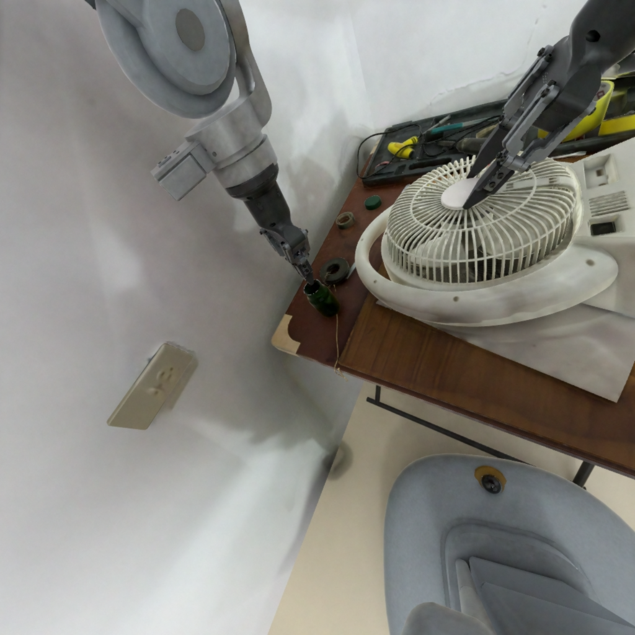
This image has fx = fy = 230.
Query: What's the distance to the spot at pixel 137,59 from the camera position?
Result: 16.7cm
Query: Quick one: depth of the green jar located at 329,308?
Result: 44.6cm
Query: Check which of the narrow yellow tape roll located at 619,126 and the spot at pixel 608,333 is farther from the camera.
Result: the narrow yellow tape roll located at 619,126
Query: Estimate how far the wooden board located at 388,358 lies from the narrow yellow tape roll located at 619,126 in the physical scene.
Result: 52.7cm
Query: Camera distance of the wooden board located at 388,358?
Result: 37.0cm
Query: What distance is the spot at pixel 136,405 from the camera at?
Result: 33.9cm
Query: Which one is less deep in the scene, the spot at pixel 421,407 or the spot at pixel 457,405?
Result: the spot at pixel 457,405
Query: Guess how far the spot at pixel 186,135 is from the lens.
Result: 22.7cm
